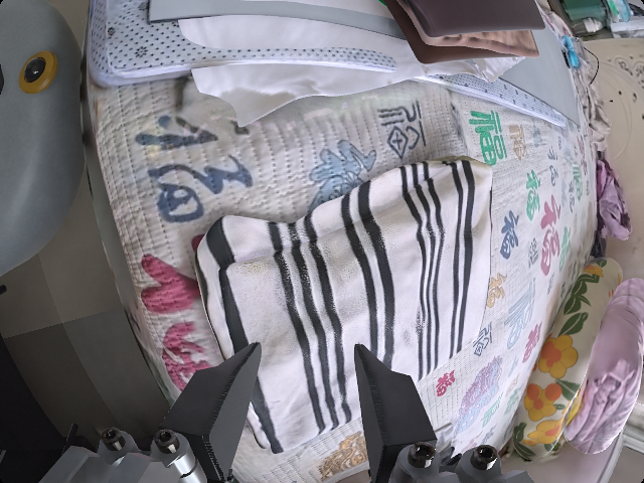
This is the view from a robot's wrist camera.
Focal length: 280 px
- Checking: how far is the grey board at (200,10) from my camera right now? Give it in cm. A rough figure will do.
- 14 cm or so.
- Report the depth value at the pink folded quilt at (627,307). Give it in cm. A rough figure will do.
- Around 53 cm.
- Is the purple crumpled cloth at (605,178) nearer to the camera than the white dotted mat at (135,51), or the other way round?
- Pretty sure it's the white dotted mat.
- I'd like to know the distance between the pink folded quilt at (627,307) and the purple crumpled cloth at (605,178). Give it in cm. A rough figure will do.
- Just about 77 cm.
